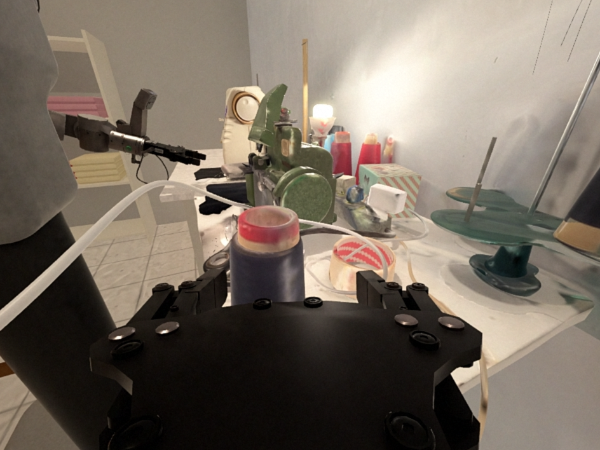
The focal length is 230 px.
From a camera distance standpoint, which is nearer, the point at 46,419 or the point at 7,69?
the point at 7,69

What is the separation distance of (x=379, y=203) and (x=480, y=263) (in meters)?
0.185

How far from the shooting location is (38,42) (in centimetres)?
28.3

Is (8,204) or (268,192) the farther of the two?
(268,192)

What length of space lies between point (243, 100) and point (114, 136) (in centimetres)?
36.8

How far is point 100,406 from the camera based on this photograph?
0.417m

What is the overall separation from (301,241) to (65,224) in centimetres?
39.2

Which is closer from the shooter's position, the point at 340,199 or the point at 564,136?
the point at 564,136

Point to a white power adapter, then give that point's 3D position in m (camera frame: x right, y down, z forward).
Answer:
[375,204], at (0.147, -0.042, 0.461)

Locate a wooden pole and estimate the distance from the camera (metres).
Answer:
[305, 59], 0.747 metres

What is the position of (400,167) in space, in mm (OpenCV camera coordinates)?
(251, -147, 590)

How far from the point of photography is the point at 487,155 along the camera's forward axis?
15.05 inches

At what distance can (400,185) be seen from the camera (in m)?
0.530

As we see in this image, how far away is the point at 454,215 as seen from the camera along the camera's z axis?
33.1 cm

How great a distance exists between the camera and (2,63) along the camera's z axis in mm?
223

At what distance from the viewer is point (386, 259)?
14.21 inches

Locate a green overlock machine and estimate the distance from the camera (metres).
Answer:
(307,192), 0.377 metres

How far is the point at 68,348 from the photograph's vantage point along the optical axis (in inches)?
13.82

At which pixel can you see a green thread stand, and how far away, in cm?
(503,219), 31.9 cm

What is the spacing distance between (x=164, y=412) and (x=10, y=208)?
0.356m

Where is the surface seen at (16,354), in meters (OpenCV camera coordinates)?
(-0.395, 0.179, 0.318)
